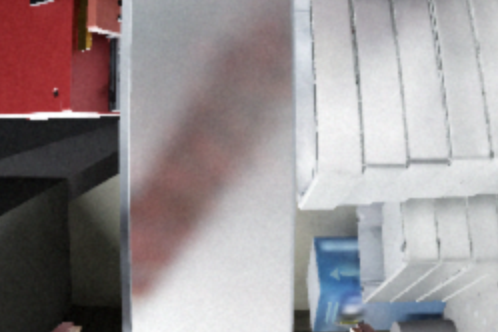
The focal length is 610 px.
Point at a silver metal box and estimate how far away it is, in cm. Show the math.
Pixel: (187, 261)
Opposite edges: (120, 119), (295, 119)
Size in pixels = 295 - 120 = 175 px
Physical size: about 4.3 cm
Depth = focal length * physical size / size in pixels = 610 * 4.3 / 175 = 15.0 cm
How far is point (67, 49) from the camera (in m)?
0.289
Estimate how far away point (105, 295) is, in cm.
126.2
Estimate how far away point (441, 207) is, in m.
0.719
